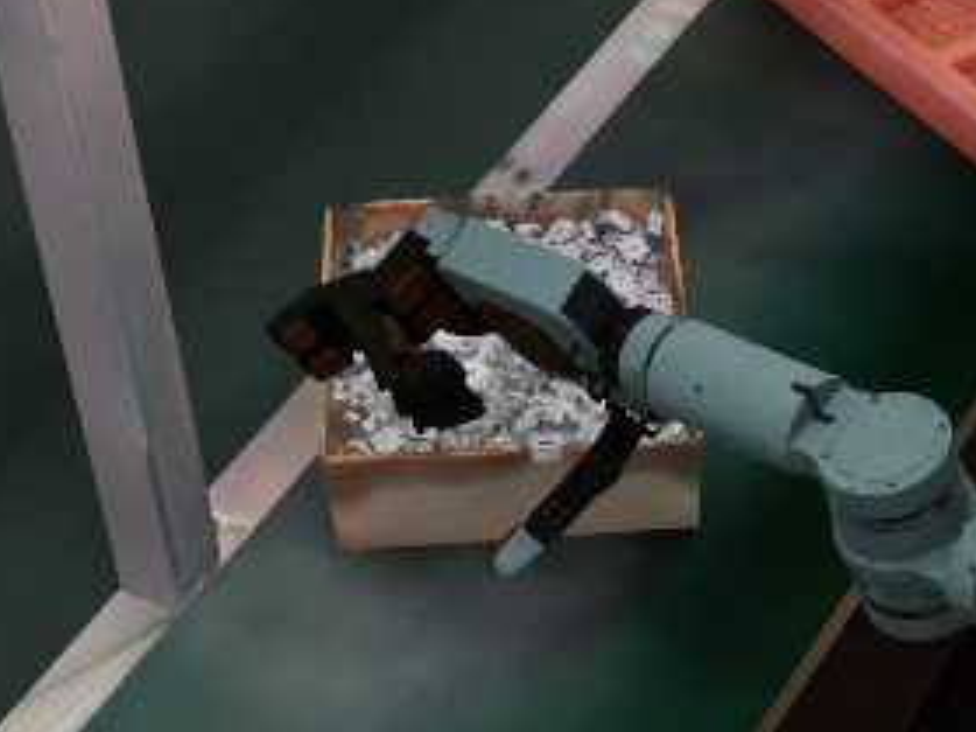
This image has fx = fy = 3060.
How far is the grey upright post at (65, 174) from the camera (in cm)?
145.1
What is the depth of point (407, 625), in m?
1.644
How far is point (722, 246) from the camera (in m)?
1.851
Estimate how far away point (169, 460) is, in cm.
158.8
